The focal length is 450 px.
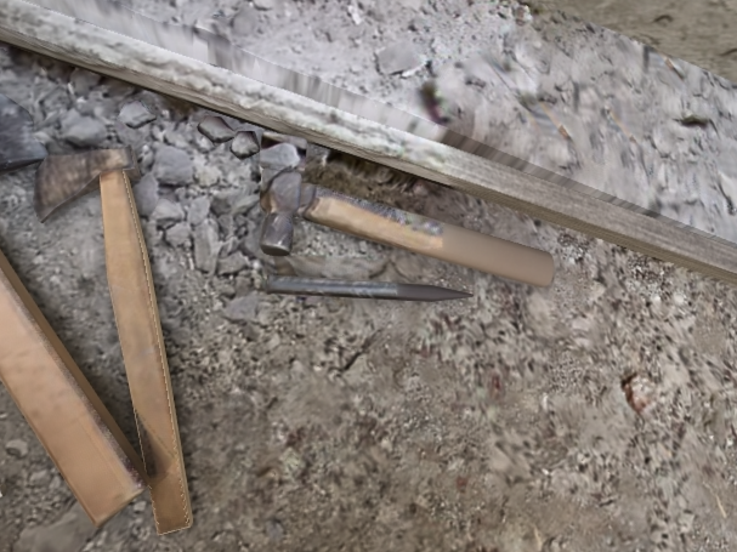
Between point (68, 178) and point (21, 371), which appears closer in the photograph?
point (21, 371)

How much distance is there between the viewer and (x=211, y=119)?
394mm

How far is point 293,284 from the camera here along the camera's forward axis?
0.375 meters

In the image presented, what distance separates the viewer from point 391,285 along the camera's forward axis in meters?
0.399

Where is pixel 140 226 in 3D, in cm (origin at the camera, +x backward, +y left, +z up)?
(-36.6, 18.9, 4.1)

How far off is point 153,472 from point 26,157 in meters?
0.265

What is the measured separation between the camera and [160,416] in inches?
12.66

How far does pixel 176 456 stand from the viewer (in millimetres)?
318

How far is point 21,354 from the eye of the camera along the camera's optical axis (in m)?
0.297

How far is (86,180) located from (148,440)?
0.690 ft

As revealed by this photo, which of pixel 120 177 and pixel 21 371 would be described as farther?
pixel 120 177

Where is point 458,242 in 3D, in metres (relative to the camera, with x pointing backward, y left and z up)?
(-0.406, -0.081, 0.031)

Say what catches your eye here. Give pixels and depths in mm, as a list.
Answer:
- wooden handled hammer (295, 194): 366 mm
- steel chisel (351, 285): 388 mm
- hatchet (140, 331): 333 mm

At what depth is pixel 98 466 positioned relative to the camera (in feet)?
0.951

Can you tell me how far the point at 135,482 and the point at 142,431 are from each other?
0.117ft

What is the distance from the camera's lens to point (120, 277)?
1.113ft

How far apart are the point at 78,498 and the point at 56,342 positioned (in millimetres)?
107

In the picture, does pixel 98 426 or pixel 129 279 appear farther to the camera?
pixel 129 279
